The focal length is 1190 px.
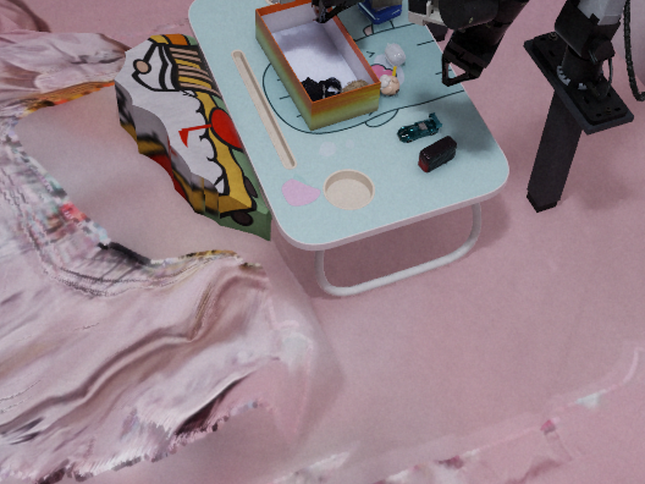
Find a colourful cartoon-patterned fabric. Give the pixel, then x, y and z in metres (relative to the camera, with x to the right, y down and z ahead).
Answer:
(163, 110), at (-0.256, -0.211, 1.908)

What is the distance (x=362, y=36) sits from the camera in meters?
2.11

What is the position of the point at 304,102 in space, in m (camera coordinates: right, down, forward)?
(-0.029, -0.230, 1.948)

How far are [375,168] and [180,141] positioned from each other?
1.042ft

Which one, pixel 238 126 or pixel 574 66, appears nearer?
pixel 574 66

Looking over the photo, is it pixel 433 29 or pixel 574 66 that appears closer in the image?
pixel 574 66

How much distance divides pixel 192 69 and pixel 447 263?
1.799 feet

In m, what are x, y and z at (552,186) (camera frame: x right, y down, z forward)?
(0.407, -0.098, 2.090)

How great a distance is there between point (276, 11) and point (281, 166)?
0.31 m

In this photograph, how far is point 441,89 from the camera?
2.04 metres

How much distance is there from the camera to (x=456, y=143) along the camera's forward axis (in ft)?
6.29

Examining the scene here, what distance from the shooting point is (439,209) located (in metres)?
1.88

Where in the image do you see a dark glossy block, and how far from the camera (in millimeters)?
(435, 155), 1900 millimeters

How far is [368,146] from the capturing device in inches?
77.05

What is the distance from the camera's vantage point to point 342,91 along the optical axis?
2.02 meters

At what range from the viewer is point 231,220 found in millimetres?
1919

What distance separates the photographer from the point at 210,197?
1.90 metres

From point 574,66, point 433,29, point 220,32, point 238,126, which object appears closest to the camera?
point 574,66

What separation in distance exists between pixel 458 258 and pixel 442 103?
0.27m
